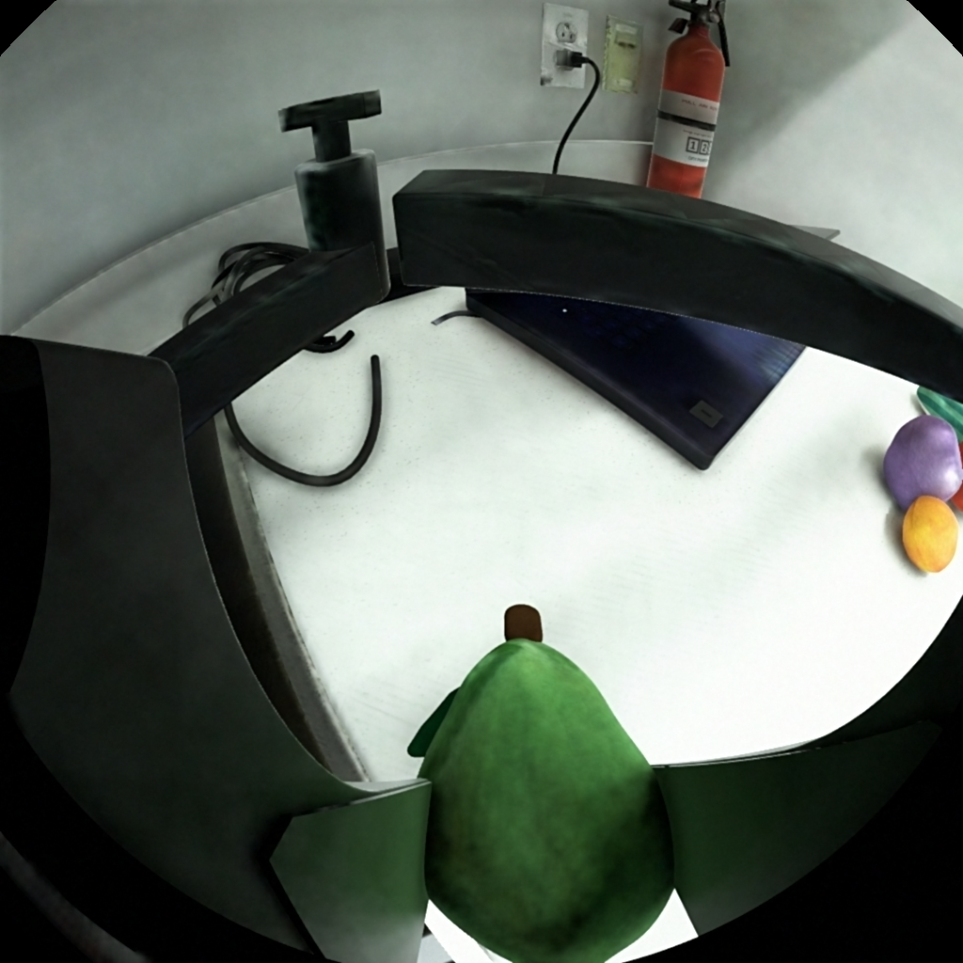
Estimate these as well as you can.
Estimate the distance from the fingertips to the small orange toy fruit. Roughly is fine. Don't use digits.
Eleven inches.
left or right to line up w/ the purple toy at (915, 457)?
Right.
